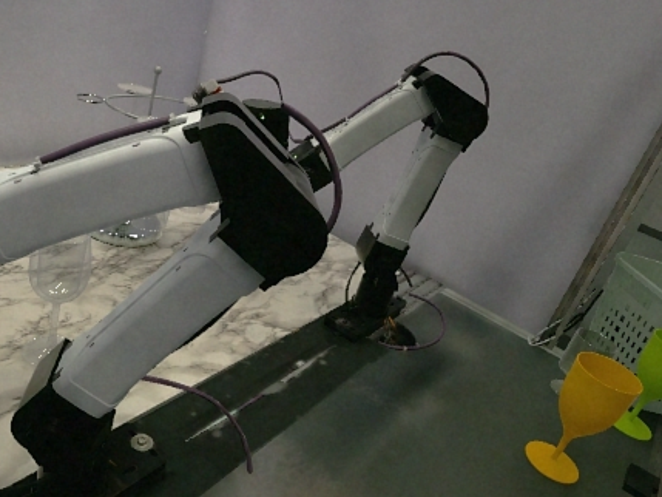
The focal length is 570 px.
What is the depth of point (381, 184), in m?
1.309
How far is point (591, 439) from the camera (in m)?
0.906
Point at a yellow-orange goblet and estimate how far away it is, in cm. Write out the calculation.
Location: (594, 382)
Edge pixels: (538, 470), (617, 362)
Apparent span = sqrt((617 - 538)^2 + (470 - 362)^2) = 134 px
Physical span: about 18.5 cm
Distance = focal length * physical span / apparent span = 570 * 18.5 / 134 = 78.7 cm
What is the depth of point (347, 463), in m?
0.718
